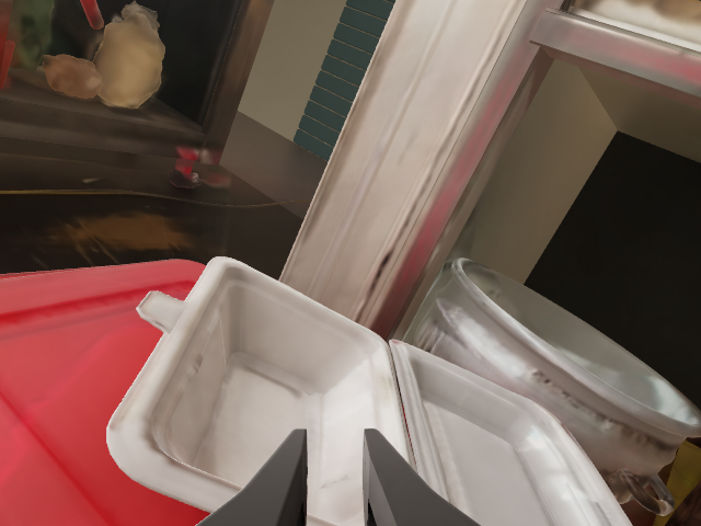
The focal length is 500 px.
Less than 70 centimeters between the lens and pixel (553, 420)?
yes
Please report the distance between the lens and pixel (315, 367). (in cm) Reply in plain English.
The depth of pixel (315, 367) is 29.3 centimeters.
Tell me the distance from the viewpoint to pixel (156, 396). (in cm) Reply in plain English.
Pixel (156, 396) sits 16.8 centimeters from the camera.
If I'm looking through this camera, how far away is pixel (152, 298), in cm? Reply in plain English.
Measured from the camera, pixel (152, 298) is 21.6 centimeters away.
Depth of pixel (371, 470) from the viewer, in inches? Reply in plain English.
Measured from the camera, pixel (371, 470) is 3.5 inches away.
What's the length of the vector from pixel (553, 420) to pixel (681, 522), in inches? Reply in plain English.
The real-world distance between pixel (553, 420) and pixel (681, 522) is approximately 14.2 inches.
